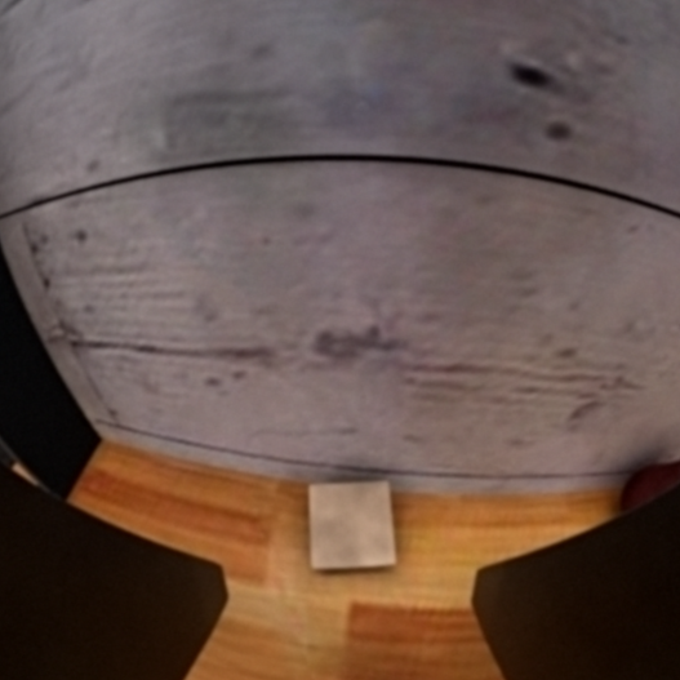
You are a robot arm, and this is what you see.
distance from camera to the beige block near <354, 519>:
11.3 centimetres.
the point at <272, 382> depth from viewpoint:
10.4 centimetres.
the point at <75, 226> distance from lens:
8.0 centimetres.
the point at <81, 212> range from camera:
7.7 centimetres.
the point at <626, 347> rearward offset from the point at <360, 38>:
2.8 centimetres.
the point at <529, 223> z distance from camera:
6.3 centimetres.
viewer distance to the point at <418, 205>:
6.5 centimetres.
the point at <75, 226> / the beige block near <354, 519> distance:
13.1 centimetres.
